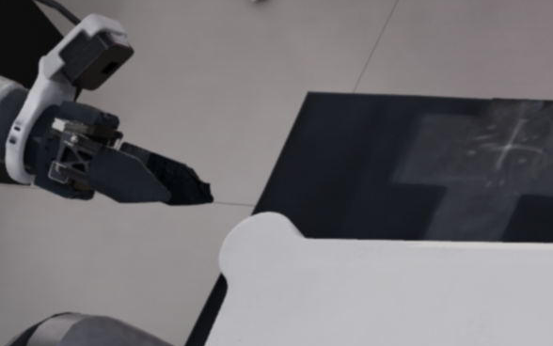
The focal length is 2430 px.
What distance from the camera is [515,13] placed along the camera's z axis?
2.86 meters

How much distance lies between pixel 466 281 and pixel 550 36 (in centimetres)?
131.6

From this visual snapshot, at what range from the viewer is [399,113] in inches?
67.62

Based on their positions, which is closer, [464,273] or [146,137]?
[464,273]

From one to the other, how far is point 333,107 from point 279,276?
0.18 metres

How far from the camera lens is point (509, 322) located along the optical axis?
1.49 m

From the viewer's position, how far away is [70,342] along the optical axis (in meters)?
1.84

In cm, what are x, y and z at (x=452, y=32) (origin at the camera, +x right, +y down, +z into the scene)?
(21.1, -16.8, 289.8)

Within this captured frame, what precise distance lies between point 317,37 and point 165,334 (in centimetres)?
44.2

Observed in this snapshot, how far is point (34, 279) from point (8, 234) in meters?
0.10

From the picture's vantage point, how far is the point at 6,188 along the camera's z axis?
3.13 m

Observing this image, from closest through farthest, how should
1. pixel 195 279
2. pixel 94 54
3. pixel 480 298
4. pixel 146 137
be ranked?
pixel 480 298 < pixel 94 54 < pixel 195 279 < pixel 146 137

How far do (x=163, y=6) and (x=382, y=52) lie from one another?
0.39m

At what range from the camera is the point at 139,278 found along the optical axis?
2901 millimetres

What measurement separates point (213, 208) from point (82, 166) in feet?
4.31

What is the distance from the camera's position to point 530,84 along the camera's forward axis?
2.78 m

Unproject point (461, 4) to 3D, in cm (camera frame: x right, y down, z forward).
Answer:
(22.3, -20.3, 292.1)

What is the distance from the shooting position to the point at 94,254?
2.97 meters

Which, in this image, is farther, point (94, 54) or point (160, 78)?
point (160, 78)

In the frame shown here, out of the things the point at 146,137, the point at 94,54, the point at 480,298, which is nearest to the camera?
the point at 480,298

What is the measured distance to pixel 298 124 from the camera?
176.3cm

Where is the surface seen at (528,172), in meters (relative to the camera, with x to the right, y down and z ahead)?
(0.168, 0.000, 1.620)

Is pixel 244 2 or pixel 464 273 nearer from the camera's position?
pixel 464 273
